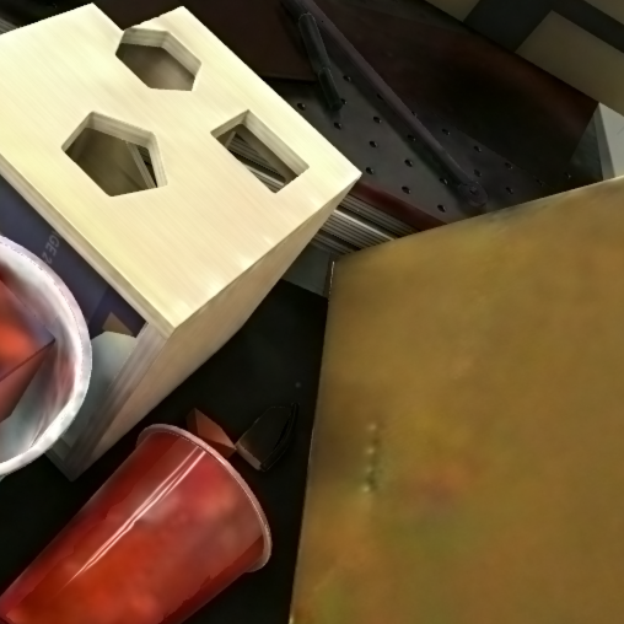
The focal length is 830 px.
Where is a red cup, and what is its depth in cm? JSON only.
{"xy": [79, 596], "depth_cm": 29.8}
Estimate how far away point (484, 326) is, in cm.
41.4
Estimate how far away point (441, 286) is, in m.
0.447
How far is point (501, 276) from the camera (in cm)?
43.0
